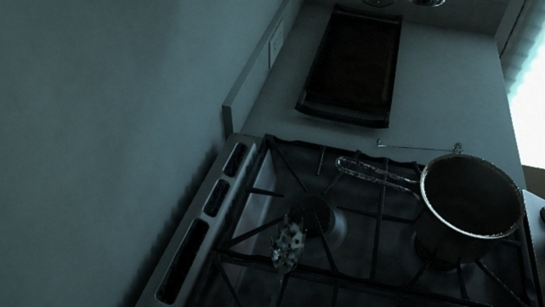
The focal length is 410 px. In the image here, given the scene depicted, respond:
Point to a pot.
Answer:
(467, 203)

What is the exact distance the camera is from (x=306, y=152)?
0.852 metres

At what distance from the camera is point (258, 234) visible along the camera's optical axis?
777mm

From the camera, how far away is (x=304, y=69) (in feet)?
3.534

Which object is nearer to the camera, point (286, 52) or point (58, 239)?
point (58, 239)

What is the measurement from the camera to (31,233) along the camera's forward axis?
410mm

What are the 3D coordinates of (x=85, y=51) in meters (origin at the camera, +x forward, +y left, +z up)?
(0.421, 0.177, 0.099)

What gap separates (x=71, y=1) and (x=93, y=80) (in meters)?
0.081

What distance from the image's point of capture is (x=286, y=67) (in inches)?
42.57

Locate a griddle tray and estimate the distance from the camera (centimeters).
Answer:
[363,70], 103.9 centimeters

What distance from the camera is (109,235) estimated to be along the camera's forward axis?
537mm

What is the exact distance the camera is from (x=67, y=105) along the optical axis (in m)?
0.415

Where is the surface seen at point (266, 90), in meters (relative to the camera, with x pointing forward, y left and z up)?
(1.016, 0.010, 0.156)

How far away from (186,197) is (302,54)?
1.844 ft

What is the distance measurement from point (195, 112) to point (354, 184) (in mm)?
354

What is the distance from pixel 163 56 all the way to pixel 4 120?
0.246 metres

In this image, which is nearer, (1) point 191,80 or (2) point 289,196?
(1) point 191,80

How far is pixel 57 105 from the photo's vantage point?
1.320 feet

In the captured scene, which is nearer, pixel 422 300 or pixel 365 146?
pixel 422 300
